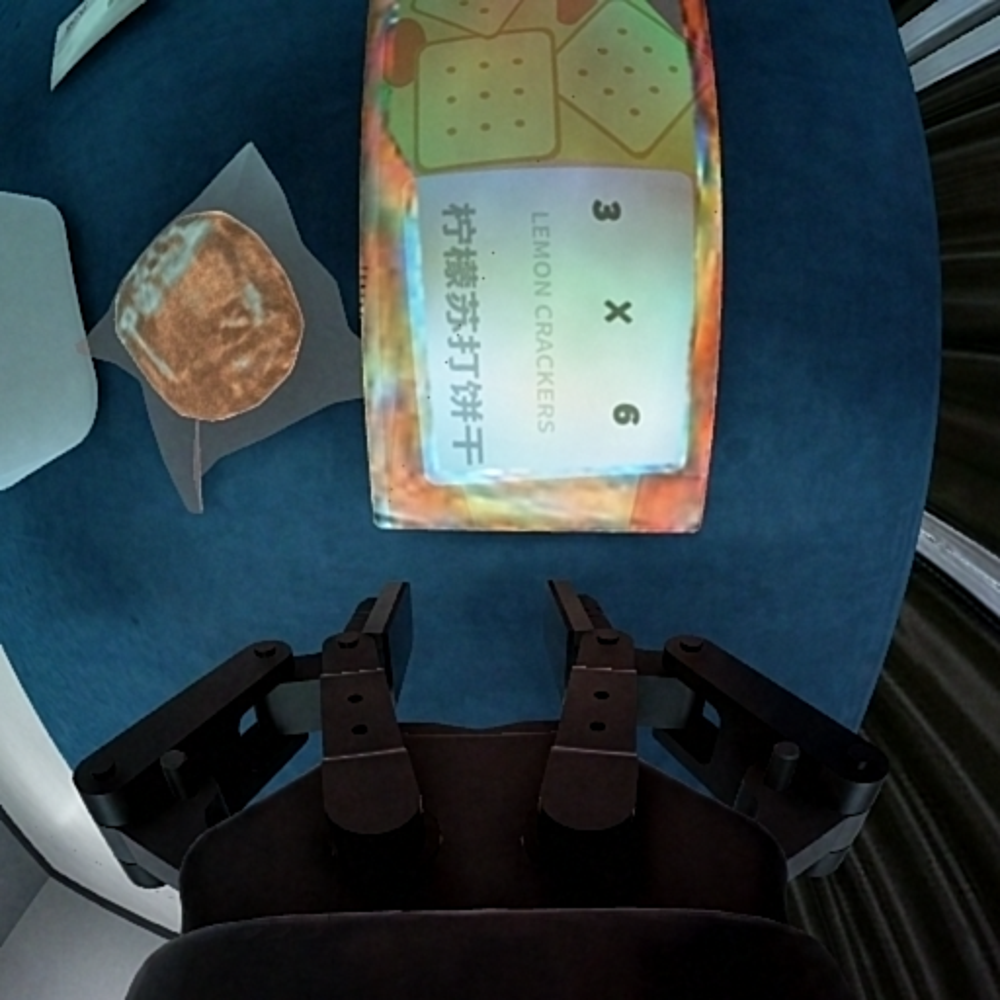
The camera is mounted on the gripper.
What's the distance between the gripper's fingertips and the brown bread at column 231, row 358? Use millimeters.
The Euclidean distance from the gripper fingertips to the brown bread at column 231, row 358 is 118 millimeters.
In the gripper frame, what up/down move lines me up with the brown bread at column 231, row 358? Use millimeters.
The gripper's vertical error to the brown bread at column 231, row 358, expressed in its own frame, is 80 millimeters up.
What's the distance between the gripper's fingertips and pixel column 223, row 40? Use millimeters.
The Euclidean distance from the gripper fingertips to pixel column 223, row 40 is 254 millimeters.
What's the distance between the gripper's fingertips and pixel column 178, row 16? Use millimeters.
The Euclidean distance from the gripper fingertips to pixel column 178, row 16 is 291 millimeters.
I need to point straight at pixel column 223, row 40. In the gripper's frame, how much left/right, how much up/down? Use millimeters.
To center pixel column 223, row 40 on the tool axis, the gripper moves 108 millimeters left and 227 millimeters up.
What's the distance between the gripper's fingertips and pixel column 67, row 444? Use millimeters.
The Euclidean distance from the gripper fingertips to pixel column 67, row 444 is 200 millimeters.
